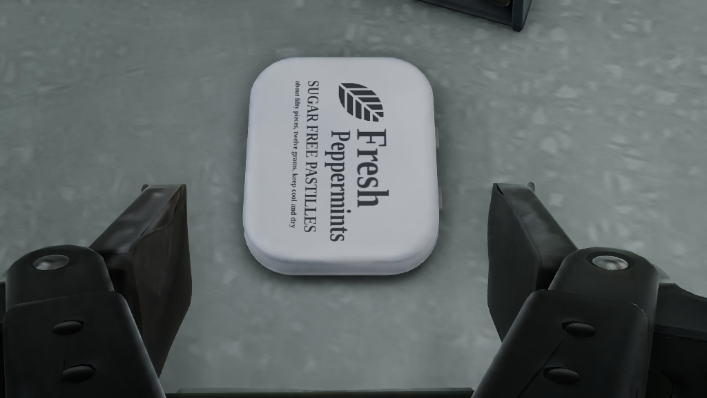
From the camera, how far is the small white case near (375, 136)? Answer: 209 millimetres
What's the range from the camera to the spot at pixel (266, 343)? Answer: 201 millimetres
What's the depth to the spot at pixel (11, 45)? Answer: 239 millimetres
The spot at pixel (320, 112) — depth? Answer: 212 millimetres
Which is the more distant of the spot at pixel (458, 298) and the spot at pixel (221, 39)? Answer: The spot at pixel (221, 39)
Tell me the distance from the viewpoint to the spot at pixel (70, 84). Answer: 233 millimetres
